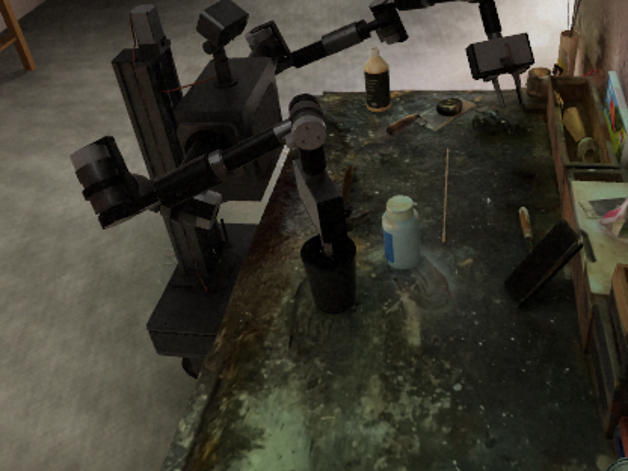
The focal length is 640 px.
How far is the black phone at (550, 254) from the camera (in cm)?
119.1
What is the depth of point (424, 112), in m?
1.775
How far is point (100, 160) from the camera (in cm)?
102.7
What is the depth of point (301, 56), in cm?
201.2
